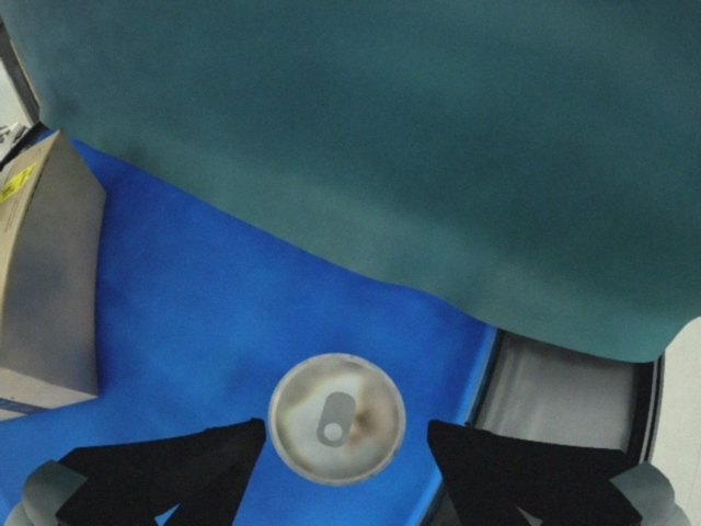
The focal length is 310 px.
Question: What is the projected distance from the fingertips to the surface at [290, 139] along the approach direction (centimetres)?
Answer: 11.0 centimeters

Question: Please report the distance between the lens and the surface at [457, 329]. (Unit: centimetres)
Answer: 21.9 centimeters

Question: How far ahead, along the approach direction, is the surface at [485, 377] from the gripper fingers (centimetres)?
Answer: 8.1 centimeters

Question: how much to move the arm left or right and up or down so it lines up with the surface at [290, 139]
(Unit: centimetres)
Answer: left 4.1 centimeters, then up 14.6 centimeters

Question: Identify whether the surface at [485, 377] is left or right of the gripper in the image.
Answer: right

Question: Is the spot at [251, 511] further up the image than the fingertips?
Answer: no

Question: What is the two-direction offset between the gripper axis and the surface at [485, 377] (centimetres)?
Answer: right 9.6 centimeters, then down 1.9 centimeters

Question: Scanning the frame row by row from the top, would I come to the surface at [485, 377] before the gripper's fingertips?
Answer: yes

